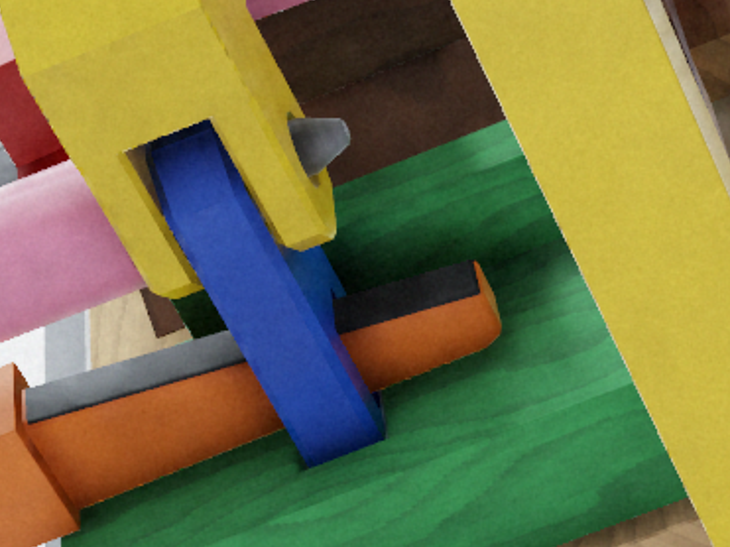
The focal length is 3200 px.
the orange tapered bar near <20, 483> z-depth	391 mm.
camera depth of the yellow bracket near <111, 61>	353 mm.
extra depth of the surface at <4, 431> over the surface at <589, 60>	168 mm.
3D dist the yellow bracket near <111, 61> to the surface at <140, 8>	7 mm.
